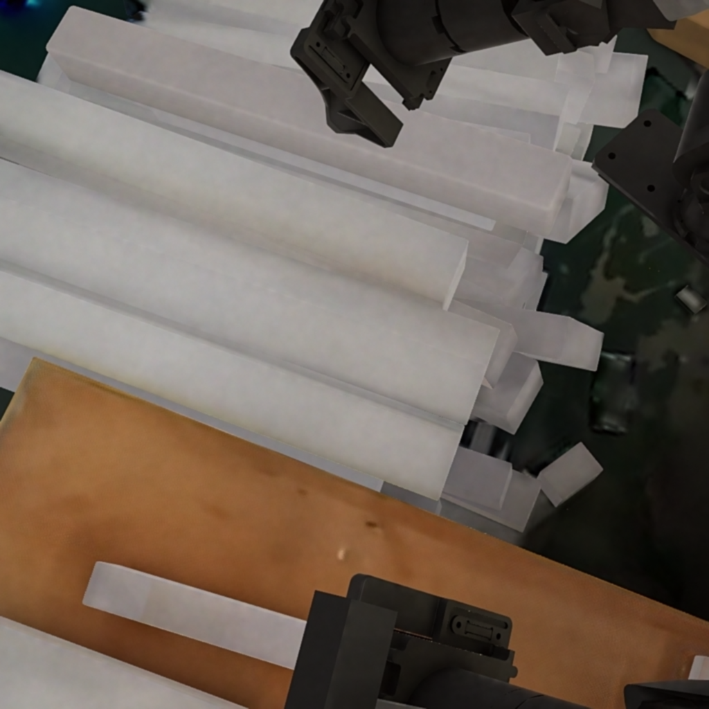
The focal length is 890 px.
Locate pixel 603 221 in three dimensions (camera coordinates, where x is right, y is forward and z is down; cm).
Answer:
(38.4, 137.4, -20.5)

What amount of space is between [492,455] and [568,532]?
5.82 inches

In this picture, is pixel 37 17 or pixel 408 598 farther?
pixel 37 17

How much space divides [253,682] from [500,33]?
451 mm

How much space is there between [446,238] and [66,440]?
13.49 inches

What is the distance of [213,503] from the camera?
2.137 ft

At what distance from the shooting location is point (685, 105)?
1418 mm

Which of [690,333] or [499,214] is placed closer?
[499,214]

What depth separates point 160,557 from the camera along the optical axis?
64.4cm

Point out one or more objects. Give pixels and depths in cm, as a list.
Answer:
- thick foam bar (302, 324): 68.7 cm
- long white foam bar (219, 87): 76.5 cm
- foam scrap (569, 464): 119.2 cm

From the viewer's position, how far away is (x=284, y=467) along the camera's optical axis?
65.4cm

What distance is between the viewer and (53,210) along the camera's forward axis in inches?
28.22

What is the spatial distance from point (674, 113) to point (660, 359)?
41.1cm

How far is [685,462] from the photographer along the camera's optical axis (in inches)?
49.40

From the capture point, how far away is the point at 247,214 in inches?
29.83

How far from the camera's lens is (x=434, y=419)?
2.295 feet

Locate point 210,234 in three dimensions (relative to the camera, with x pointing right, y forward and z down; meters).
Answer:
(-0.121, 0.752, -0.101)

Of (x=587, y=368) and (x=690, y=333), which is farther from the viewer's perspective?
(x=690, y=333)
